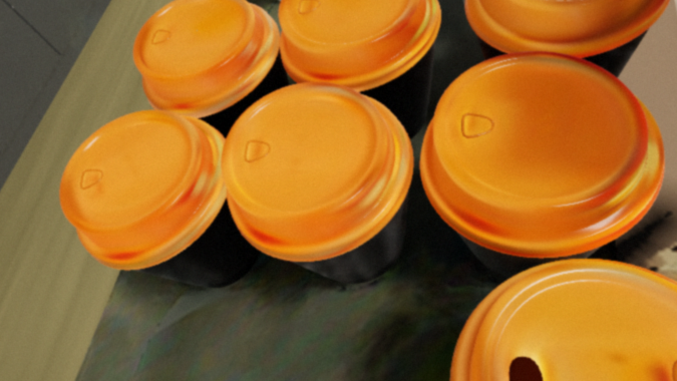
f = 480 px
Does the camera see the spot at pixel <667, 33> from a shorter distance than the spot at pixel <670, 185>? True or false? False
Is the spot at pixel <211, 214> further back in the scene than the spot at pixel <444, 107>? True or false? True
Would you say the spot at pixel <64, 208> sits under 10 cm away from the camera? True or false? False
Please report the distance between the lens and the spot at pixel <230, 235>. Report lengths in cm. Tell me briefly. 25.3 cm, roughly.
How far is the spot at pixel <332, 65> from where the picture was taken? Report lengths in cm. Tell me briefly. Roughly 24.0 cm.
